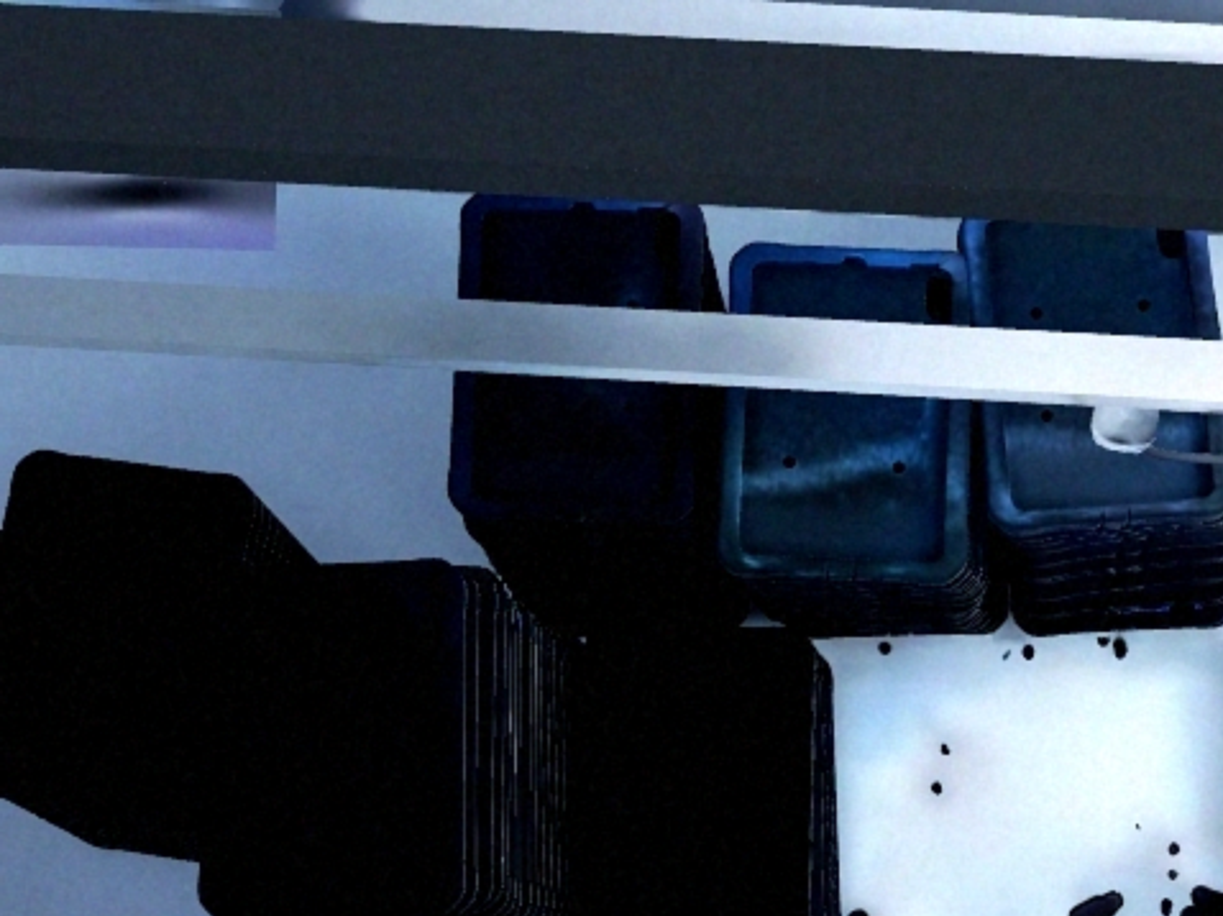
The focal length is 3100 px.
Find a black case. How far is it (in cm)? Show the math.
Pixel: (697, 784)
Endpoints: (578, 784), (810, 789)
Size in the image = √((810 - 578)² + (789 - 784)²) = 232 px
Physical size ≈ 14.6 cm
Depth = focal length × physical size / size in the image = 3100 × 14.6 / 232 = 195.1 cm
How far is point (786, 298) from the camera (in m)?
1.86
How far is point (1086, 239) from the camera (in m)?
1.87
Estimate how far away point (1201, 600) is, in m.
2.02
